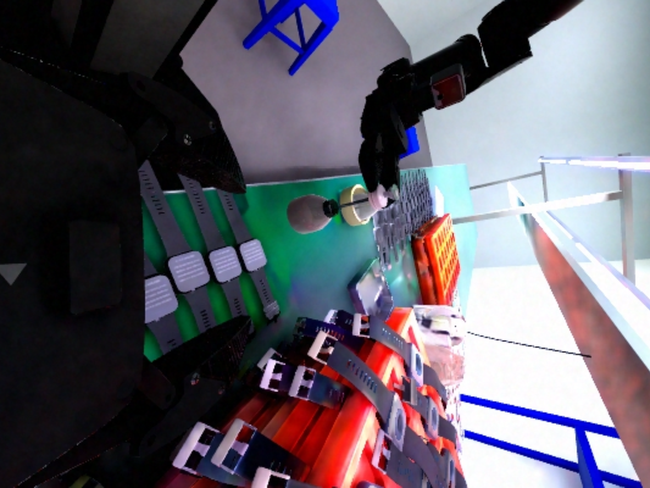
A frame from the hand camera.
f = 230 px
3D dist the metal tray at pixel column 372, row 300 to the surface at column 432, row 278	42.8 cm
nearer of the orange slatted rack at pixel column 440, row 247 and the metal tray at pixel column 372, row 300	the metal tray
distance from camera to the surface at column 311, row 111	173.9 cm
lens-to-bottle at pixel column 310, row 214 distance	38.4 cm
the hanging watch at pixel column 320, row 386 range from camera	19.3 cm
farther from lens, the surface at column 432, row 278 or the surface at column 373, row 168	the surface at column 432, row 278
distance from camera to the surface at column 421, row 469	21.3 cm
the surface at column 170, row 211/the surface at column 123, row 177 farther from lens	the surface at column 170, row 211
